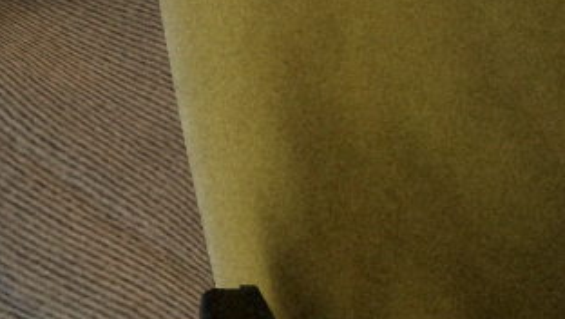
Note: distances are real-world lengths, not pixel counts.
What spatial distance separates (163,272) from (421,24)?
1.884 feet

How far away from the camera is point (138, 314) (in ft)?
2.122

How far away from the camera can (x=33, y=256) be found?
0.665m

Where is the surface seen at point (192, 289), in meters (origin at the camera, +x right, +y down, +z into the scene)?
(-0.045, 0.065, 0.664)

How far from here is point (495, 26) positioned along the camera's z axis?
0.087 m

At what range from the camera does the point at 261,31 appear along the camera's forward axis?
5.78 inches

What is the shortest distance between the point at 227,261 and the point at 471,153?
0.339ft

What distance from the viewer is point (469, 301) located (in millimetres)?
124

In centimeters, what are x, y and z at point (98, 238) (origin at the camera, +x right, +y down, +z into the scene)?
(-9.4, 4.0, 67.3)

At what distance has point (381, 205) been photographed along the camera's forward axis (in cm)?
13.1

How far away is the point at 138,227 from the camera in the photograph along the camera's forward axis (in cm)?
68.3

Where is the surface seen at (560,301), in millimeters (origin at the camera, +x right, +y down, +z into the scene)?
(22, 11, 109)

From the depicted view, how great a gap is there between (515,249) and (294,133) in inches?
1.68

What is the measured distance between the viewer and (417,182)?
0.120 m

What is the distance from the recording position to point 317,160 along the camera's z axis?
0.143 metres
